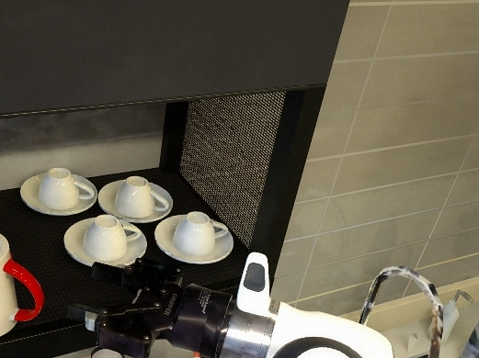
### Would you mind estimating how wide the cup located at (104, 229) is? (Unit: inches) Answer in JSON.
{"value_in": 2.4}

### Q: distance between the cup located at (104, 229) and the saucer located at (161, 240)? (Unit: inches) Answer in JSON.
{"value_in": 4.1}

